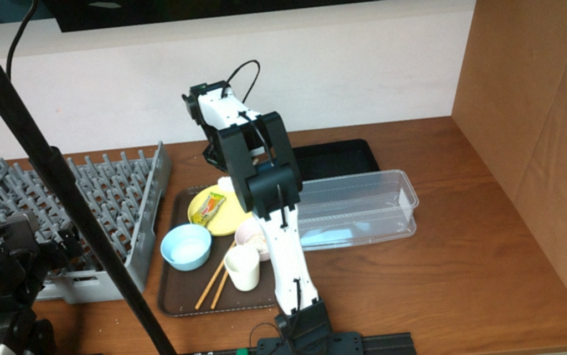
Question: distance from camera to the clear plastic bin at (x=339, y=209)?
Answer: 1083 millimetres

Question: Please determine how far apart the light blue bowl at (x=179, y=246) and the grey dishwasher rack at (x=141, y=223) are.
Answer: 113 millimetres

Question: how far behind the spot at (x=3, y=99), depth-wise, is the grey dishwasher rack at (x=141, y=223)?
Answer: 630 millimetres

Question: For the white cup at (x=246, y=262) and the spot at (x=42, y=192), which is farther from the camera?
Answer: the spot at (x=42, y=192)

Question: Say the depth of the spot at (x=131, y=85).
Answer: 1230 millimetres

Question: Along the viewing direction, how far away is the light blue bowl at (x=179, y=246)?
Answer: 1033 millimetres

